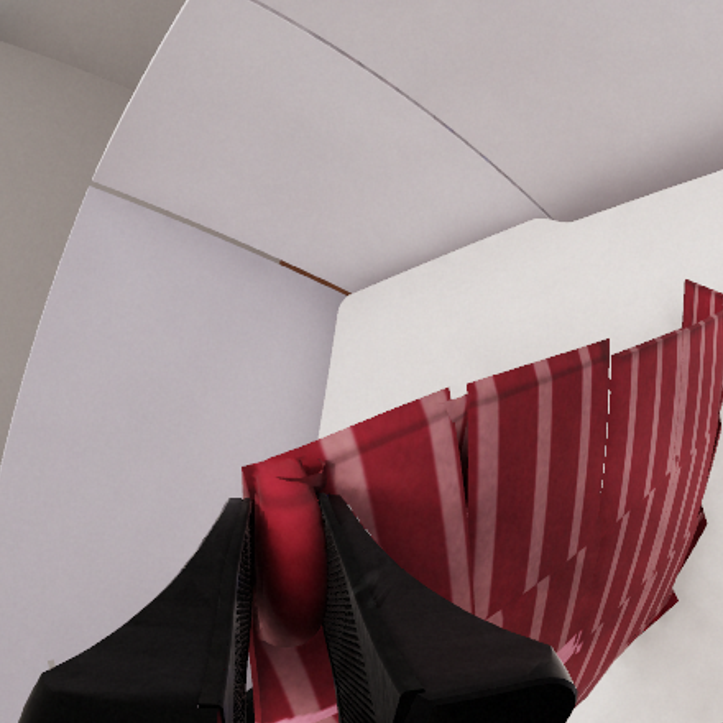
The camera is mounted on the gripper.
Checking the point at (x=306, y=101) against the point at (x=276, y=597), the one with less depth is the point at (x=276, y=597).
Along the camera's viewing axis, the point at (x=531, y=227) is 61 centimetres out.
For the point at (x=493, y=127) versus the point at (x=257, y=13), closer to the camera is the point at (x=257, y=13).
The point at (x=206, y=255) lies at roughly 75 centimetres from the camera.
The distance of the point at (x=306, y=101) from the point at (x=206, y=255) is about 34 centimetres.
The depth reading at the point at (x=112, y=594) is 57 centimetres.
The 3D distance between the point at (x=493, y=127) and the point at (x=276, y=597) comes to 52 centimetres.
